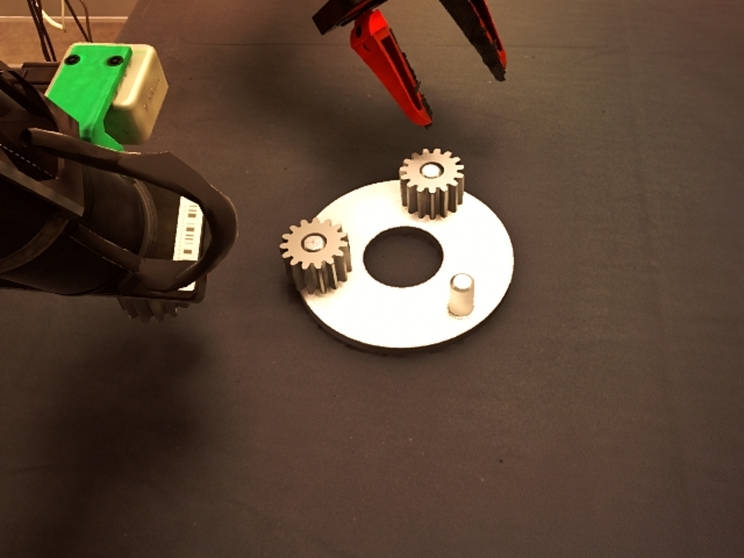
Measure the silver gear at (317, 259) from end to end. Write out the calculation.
True size: about 4.5 cm
Endpoints: (310, 223), (324, 293)
Size in the image = sqrt((324 - 310)^2 + (293 - 223)^2) = 71 px
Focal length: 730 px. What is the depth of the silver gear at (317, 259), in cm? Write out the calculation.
Distance = focal length * true size / size in the image = 730 * 4.5 / 71 = 46.3 cm
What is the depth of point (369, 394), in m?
0.410
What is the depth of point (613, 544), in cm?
35.0
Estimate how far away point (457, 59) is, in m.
0.597
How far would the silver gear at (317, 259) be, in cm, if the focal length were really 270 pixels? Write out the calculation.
Distance = focal length * true size / size in the image = 270 * 4.5 / 71 = 17.1 cm
